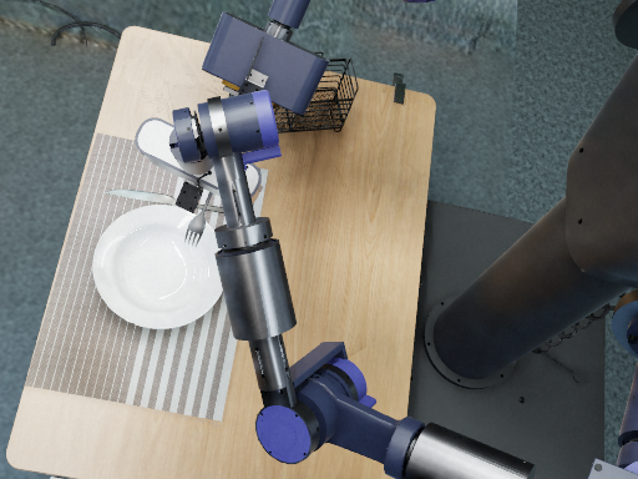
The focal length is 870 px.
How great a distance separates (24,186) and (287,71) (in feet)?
3.654

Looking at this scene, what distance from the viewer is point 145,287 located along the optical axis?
1.400m

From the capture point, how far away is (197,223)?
1283 mm

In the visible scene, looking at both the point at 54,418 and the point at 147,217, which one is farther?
the point at 147,217

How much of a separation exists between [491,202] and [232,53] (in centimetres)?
128.4

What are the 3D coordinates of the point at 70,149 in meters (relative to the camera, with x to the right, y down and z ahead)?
(-0.612, -0.222, 2.149)

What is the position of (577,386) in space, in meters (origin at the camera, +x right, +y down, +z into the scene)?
(0.512, 0.290, 1.730)

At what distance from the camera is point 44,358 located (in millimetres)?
1332

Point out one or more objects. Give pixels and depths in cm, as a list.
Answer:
- metal fork (195, 226): 128.4 cm

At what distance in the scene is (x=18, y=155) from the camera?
83.27 inches

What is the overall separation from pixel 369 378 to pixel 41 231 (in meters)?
0.997

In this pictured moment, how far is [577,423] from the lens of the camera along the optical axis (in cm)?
170.0

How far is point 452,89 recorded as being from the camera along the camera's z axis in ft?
8.034

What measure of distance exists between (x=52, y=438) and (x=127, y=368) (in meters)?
0.148

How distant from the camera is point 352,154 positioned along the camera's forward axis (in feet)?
5.188

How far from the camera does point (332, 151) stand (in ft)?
5.167

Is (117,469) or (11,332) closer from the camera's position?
(117,469)

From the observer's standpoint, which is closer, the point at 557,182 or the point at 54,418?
the point at 54,418
